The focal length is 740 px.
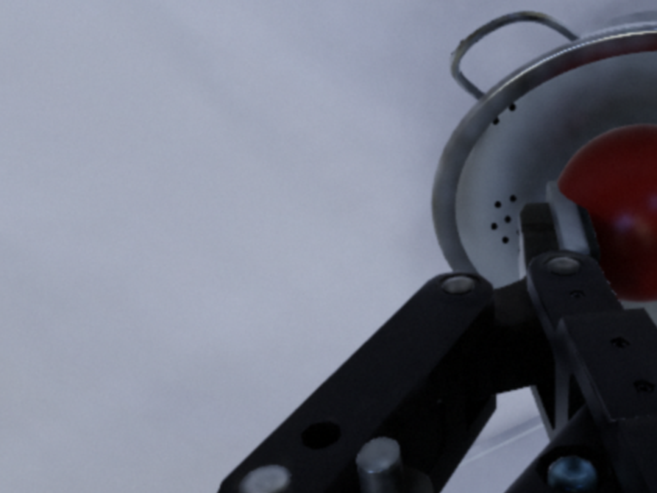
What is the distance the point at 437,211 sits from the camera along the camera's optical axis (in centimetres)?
17.5

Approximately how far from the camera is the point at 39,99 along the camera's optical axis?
0.745ft

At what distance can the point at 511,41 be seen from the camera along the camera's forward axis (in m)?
0.20

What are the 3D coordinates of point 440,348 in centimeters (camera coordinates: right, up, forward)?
(1.6, -1.5, 10.4)

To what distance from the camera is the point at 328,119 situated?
0.734 ft

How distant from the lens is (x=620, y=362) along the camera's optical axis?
3.41 inches

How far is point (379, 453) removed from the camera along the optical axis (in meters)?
0.09

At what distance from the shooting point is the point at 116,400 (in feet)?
1.04

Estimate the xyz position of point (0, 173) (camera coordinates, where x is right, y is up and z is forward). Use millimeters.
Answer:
(-91, 20, 245)

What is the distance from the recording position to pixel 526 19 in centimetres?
13.7

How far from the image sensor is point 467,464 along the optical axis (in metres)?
0.33

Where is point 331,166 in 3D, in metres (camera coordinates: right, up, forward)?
(0.003, 0.024, 0.235)
